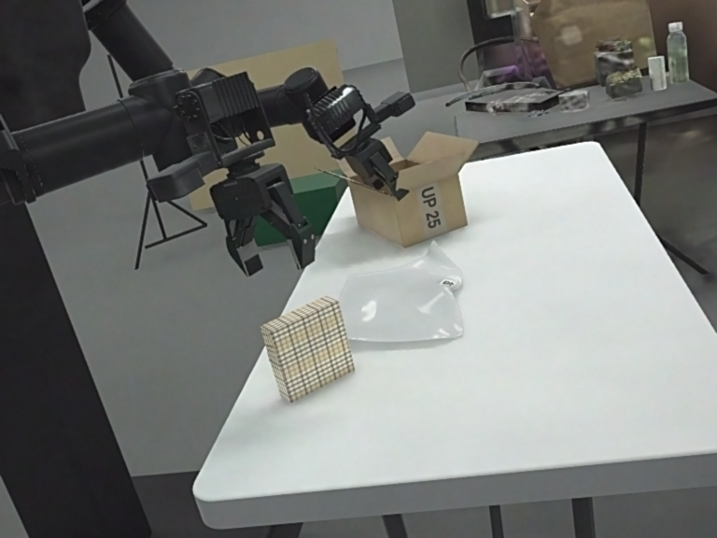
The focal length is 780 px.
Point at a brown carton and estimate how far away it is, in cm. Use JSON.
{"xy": [403, 226], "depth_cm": 139.5}
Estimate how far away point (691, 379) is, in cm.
83.6
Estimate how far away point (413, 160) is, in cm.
157.6
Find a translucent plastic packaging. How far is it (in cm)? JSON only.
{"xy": [382, 297], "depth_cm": 120.9}
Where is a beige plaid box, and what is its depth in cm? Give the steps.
Location: (317, 327)
Endpoints: (271, 366), (346, 332)
Size in pixels = √((346 − 271)² + (366 − 332)²) = 82 px
Physical size ≈ 10.4 cm
Distance = focal length × physical size / size in pixels = 780 × 10.4 / 82 = 98.9 cm
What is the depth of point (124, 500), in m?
1.612
